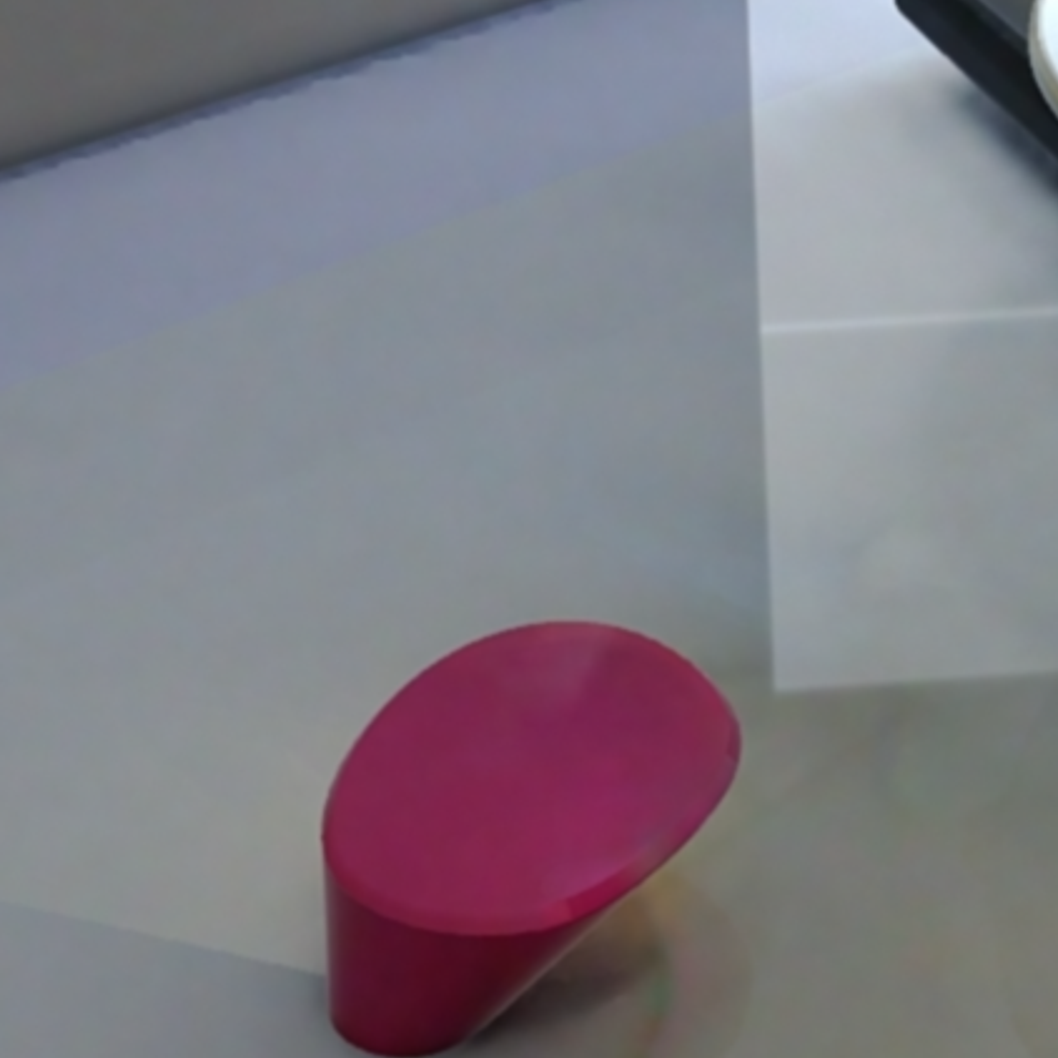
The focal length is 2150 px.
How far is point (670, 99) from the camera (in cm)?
205.5
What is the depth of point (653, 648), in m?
1.147
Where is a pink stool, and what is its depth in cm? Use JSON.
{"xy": [472, 886], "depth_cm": 99.3}
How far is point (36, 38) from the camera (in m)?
1.890
